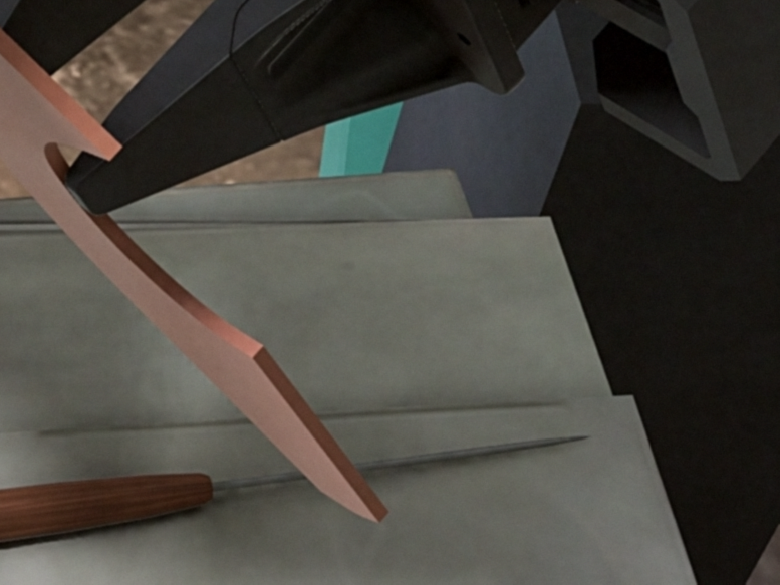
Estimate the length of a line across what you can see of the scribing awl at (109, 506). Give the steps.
True size ≈ 1.0 cm
Edge pixels: (105, 477), (112, 523)
Size in pixels = √((112 - 105)² + (523 - 477)²) = 47 px
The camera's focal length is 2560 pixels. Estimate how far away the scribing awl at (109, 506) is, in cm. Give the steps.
Depth = focal length × true size / size in pixels = 2560 × 1.0 / 47 = 54.5 cm
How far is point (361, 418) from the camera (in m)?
0.622
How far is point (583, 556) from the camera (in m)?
0.606
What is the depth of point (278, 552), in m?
0.593
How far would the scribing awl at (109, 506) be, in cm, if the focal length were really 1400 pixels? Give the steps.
Depth = focal length × true size / size in pixels = 1400 × 1.0 / 47 = 29.8 cm
